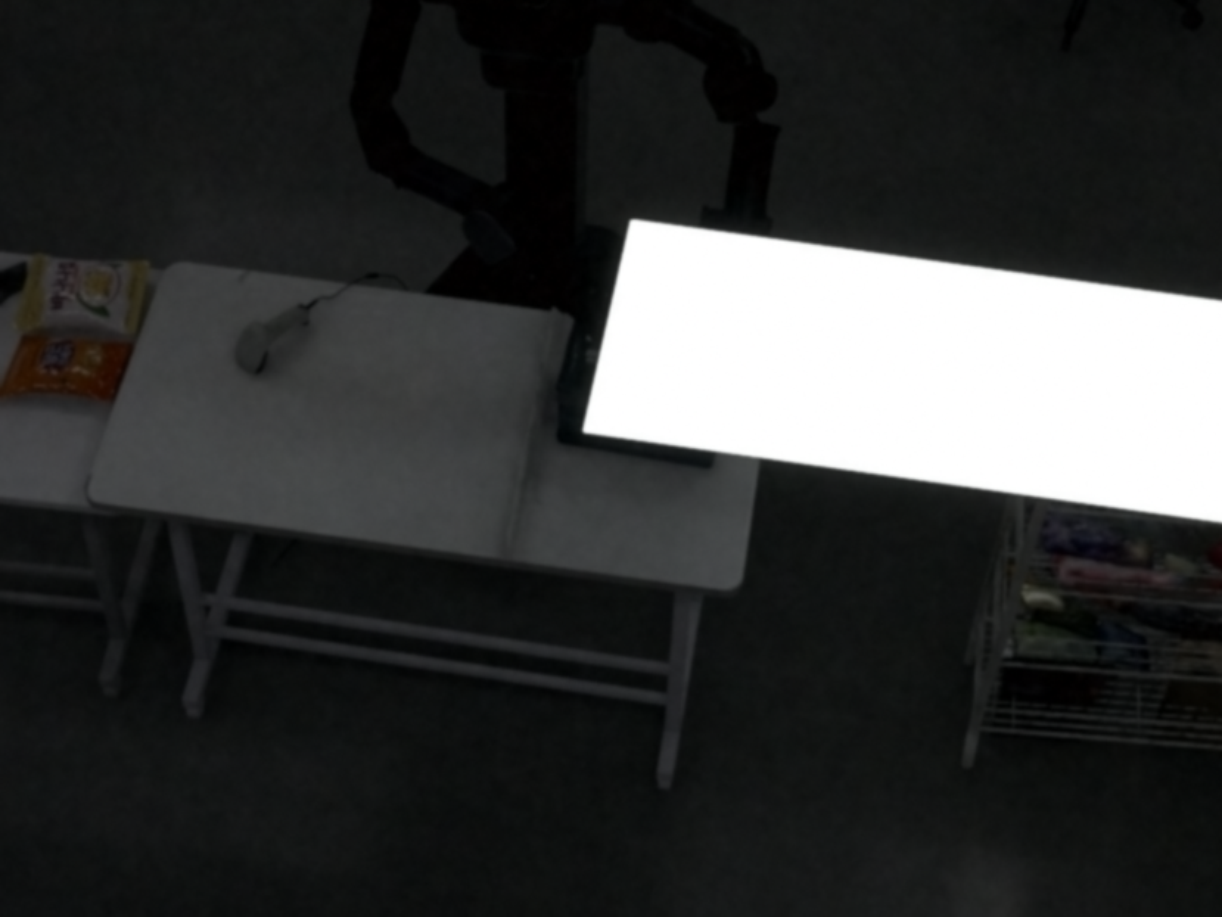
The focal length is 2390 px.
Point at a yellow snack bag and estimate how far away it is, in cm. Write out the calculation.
Location: (53, 279)
Opposite edges: (23, 292), (141, 300)
Size in the image = √((141 - 23)² + (300 - 292)²) = 118 px
Actual size ≈ 22.9 cm
Depth = focal length · actual size / size in the image = 2390 · 22.9 / 118 = 463.8 cm
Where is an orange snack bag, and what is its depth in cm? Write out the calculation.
Location: (78, 367)
Opposite edges: (9, 365), (120, 369)
Size in the image = √((120 - 9)² + (369 - 365)²) = 111 px
Actual size ≈ 21.6 cm
Depth = focal length · actual size / size in the image = 2390 · 21.6 / 111 = 465.1 cm
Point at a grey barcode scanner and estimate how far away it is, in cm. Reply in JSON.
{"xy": [261, 339], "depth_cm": 448.3}
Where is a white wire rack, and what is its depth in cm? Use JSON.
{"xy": [1022, 571], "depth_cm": 436.2}
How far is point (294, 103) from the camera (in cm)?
605.0
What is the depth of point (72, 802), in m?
4.79
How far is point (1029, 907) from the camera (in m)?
4.78
